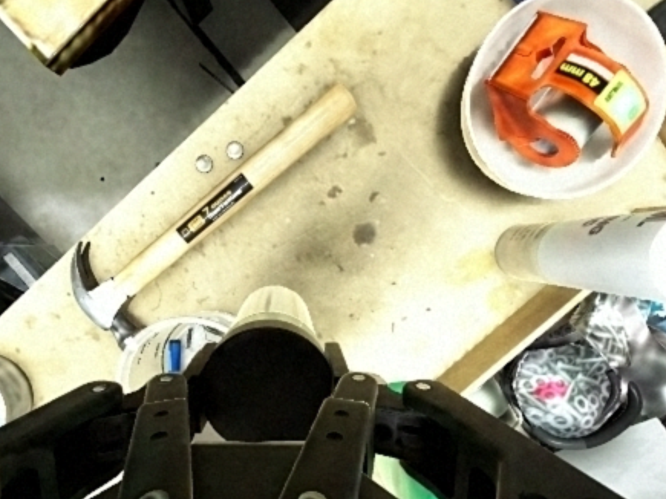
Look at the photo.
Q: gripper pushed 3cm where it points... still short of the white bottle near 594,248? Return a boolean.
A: True
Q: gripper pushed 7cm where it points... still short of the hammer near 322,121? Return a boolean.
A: True
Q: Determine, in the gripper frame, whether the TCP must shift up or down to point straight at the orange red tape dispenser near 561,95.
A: Move up.
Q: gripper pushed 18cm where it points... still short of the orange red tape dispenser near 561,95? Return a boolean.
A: False
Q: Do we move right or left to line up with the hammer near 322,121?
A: Right!
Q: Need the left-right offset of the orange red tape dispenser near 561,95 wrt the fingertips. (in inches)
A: Should be 8.0in right.
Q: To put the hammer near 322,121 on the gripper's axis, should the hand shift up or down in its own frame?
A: It's up in the gripper's frame.
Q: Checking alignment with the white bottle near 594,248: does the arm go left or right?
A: I'm going with right.
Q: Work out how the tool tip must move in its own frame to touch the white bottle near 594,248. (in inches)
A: It's 7.4in right, 1.9in up and 2.0in forward.
